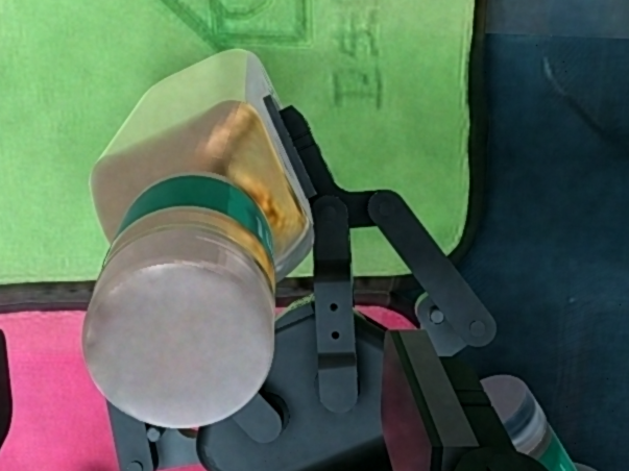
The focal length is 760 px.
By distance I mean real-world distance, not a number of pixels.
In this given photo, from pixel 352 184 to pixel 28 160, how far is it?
153 mm

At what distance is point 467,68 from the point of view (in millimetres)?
348

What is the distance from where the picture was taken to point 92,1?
1.065 ft

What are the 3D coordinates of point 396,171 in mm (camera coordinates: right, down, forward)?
(39, -31, 363)

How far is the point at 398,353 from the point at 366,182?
9.32 inches

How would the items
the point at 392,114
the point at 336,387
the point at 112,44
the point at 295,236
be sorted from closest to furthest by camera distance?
1. the point at 295,236
2. the point at 336,387
3. the point at 112,44
4. the point at 392,114

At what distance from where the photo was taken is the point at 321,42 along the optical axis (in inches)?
13.38

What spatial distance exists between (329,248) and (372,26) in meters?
0.13

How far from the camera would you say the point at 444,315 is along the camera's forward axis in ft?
0.82

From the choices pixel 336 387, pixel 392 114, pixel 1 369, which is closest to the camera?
pixel 1 369

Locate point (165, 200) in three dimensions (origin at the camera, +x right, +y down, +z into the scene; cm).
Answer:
(-3.6, -0.8, 18.0)

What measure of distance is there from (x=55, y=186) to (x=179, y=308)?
0.23 metres

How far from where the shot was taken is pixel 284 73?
343 millimetres

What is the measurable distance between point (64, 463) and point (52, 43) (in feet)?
0.73

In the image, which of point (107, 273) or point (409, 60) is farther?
point (409, 60)

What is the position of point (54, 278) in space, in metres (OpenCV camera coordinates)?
(-0.128, 0.021, 0.370)

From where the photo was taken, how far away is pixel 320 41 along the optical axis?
340 mm

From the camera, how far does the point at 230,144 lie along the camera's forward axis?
0.21 meters

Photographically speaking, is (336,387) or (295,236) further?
(336,387)

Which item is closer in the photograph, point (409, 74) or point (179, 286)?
point (179, 286)

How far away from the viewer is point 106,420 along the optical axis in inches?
15.71

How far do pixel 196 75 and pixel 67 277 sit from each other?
0.445 ft

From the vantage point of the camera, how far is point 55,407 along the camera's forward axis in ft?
1.29
